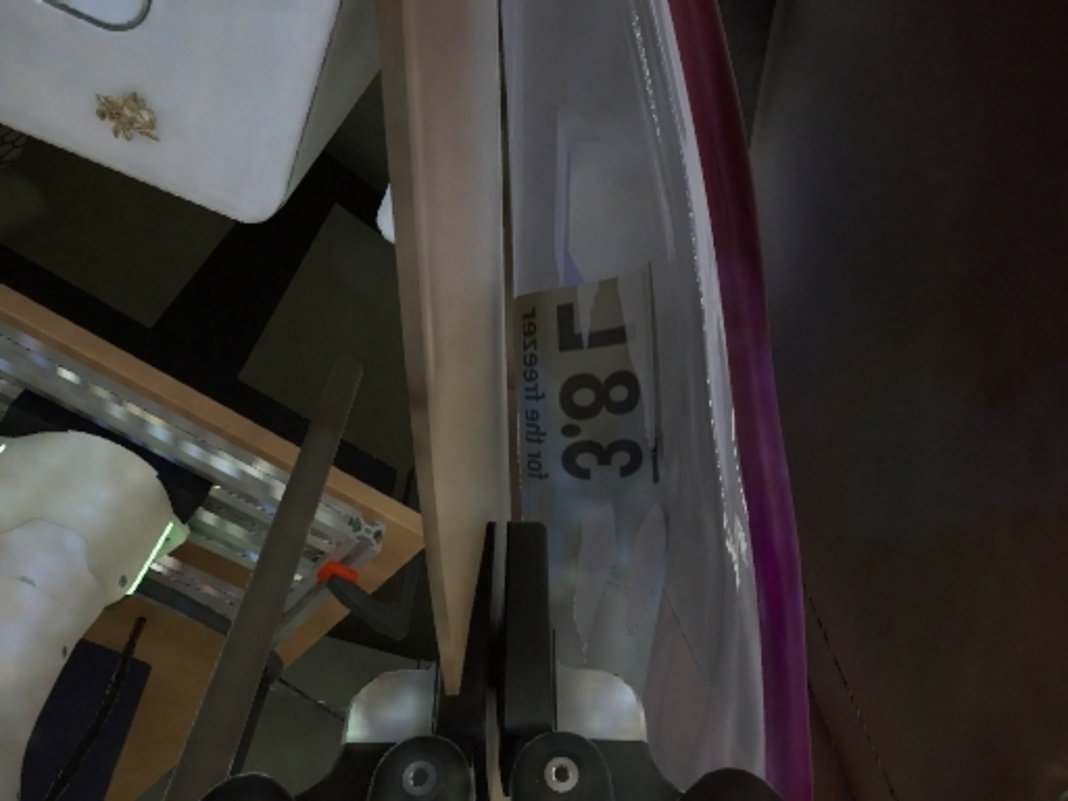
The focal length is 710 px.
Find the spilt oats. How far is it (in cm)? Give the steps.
Pixel: (132, 103)
Edges: (128, 95), (128, 141)
Span in the image = 141 - 95 = 46 px
Physical span: about 2.8 cm
Depth = focal length * physical span / span in the image = 710 * 2.8 / 46 = 43.2 cm
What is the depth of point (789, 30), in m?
0.223
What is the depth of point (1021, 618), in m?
0.131
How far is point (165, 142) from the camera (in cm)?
42.8
